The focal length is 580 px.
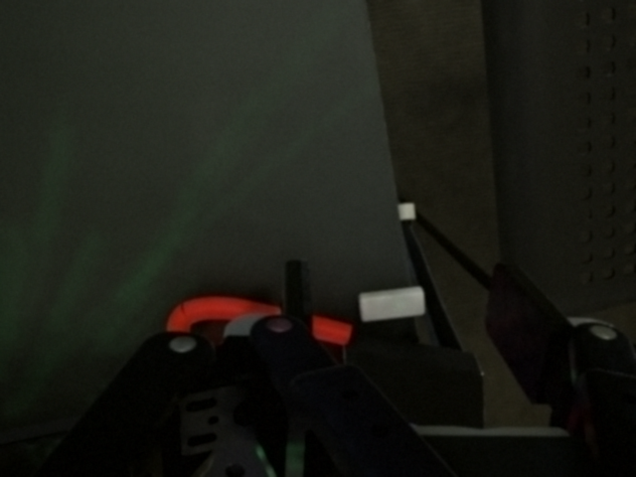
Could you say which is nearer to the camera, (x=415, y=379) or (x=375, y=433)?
(x=375, y=433)

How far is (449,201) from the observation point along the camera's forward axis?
1009 millimetres

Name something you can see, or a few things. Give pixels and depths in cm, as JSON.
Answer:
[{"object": "black chair", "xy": [532, 103], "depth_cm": 51.8}]

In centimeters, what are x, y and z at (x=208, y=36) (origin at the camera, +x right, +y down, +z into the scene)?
(-3.3, -6.0, 17.4)

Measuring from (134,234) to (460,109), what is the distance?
33.03 inches

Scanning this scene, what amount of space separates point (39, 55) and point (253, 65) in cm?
6.4

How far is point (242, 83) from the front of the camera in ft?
0.59

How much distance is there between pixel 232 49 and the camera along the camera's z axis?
17.5 centimetres

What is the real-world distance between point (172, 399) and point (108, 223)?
0.11m

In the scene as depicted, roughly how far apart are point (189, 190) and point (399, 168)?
822 mm

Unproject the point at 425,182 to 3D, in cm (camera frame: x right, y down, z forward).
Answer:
(18.4, -9.6, 99.6)

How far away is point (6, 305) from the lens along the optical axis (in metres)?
0.20

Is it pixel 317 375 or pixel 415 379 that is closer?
pixel 317 375

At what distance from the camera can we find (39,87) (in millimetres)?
178

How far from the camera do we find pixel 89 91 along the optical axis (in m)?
0.18

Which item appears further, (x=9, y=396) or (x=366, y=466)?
(x=9, y=396)

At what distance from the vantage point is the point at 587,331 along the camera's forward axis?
0.400 feet

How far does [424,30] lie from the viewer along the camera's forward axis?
908 millimetres
